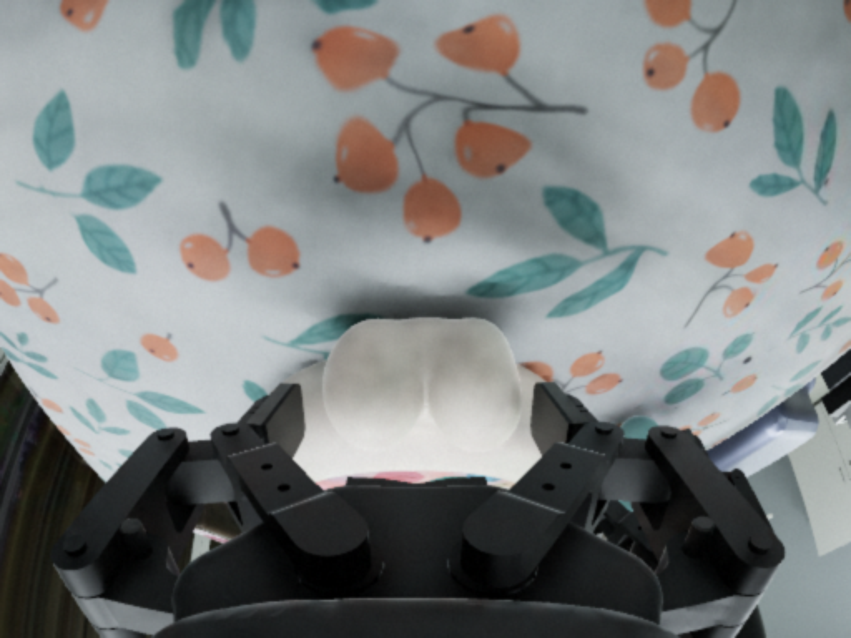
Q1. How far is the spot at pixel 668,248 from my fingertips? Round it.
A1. 12 cm, roughly.

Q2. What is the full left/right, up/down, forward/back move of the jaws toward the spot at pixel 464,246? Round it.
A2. Estimate: 2 cm right, 6 cm up and 1 cm forward.

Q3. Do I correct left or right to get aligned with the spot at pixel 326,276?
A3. From what I can see, left.

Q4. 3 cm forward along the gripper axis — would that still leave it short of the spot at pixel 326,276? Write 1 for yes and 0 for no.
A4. 0

